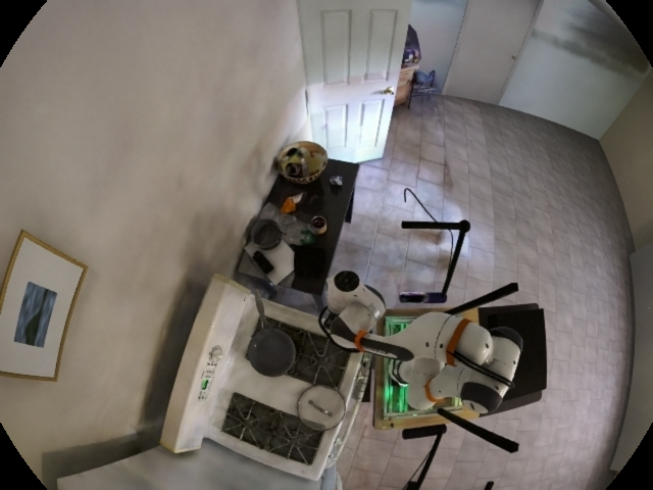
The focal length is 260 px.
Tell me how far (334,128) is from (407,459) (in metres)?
2.852

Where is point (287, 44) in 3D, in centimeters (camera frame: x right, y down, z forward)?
(-22.0, -112.1, 111.2)

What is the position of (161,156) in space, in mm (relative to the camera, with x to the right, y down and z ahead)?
(-518, -278, 656)

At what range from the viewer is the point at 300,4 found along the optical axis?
1.004 meters

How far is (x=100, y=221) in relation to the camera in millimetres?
492

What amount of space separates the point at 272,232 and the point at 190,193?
0.643 m

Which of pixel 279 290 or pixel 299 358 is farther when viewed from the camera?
pixel 279 290

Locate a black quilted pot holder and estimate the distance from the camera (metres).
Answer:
(311, 257), 1.389 metres

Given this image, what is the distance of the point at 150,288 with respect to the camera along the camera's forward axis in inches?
29.40

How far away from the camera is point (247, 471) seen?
2.487ft

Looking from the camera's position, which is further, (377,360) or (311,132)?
(311,132)

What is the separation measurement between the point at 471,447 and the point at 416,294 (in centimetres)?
169.3

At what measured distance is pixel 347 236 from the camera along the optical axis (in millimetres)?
2253

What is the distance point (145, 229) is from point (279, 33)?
3.742 ft

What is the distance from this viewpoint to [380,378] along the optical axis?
1085 millimetres

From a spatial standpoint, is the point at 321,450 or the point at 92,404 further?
the point at 321,450

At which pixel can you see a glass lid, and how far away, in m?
[331, 410], 0.905 m

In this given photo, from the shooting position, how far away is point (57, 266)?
36.4 cm

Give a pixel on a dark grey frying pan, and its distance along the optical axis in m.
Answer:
[278, 346], 1.025 m

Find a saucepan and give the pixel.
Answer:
(265, 230)

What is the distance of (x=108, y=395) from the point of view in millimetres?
543

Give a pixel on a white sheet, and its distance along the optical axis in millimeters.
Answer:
[285,256], 1394 millimeters
